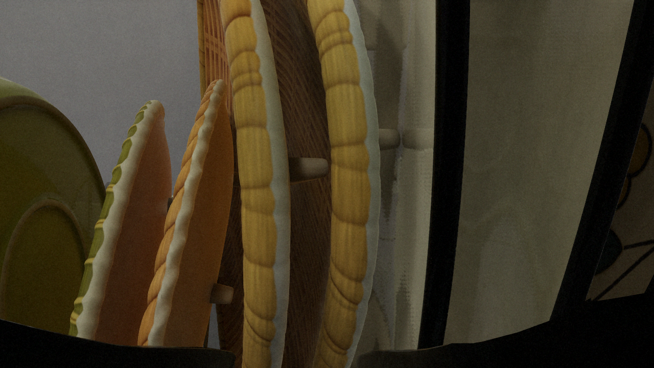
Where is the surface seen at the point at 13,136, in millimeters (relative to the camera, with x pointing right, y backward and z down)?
(-125, -168, -19)

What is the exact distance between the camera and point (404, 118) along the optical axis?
0.357 feet

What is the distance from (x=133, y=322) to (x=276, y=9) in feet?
0.490

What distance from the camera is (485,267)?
133 mm

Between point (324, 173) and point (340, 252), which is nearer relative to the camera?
point (340, 252)

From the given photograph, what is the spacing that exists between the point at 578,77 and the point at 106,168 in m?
0.456

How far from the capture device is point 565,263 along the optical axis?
0.267 feet

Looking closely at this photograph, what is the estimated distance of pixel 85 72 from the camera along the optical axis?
396mm

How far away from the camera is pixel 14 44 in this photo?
381mm

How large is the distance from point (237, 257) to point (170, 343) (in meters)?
0.120

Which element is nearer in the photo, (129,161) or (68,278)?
(129,161)

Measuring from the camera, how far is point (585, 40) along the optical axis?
7.6 cm

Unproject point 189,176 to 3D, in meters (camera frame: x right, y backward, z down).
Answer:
(-0.039, -0.122, -0.002)

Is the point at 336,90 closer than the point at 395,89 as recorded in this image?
Yes

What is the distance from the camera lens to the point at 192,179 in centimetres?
12.2

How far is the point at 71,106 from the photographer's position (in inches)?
16.11

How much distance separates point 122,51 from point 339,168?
0.382 meters

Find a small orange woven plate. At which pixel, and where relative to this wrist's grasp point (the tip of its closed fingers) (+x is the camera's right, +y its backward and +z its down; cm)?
(213,179), offset (-3.2, -6.6, -3.0)
